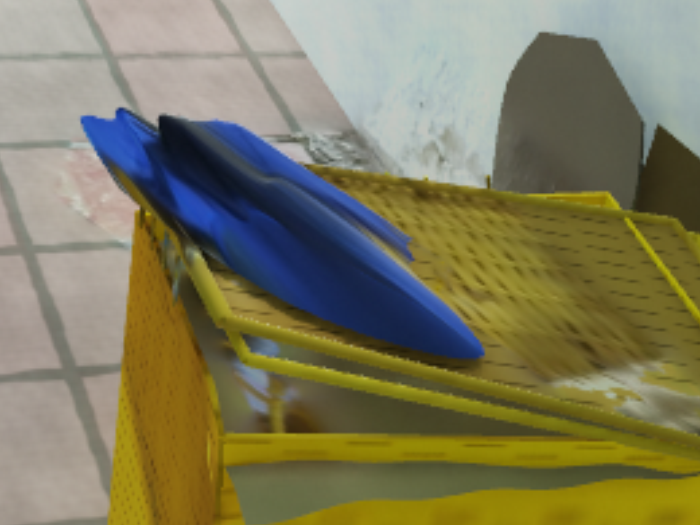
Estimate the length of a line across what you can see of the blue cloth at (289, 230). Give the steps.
Actual size ≈ 43.9 cm
Edges: (116, 117), (481, 357)
Apparent size = √((481 − 116)² + (357 − 117)²) = 437 px
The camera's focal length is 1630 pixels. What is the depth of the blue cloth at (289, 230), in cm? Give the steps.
Depth = focal length × actual size / apparent size = 1630 × 43.9 / 437 = 163.7 cm
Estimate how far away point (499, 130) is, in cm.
252.2
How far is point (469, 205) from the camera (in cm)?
187.6
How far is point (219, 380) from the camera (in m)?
1.616
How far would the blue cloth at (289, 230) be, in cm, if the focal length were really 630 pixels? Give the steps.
Depth = focal length × actual size / apparent size = 630 × 43.9 / 437 = 63.3 cm
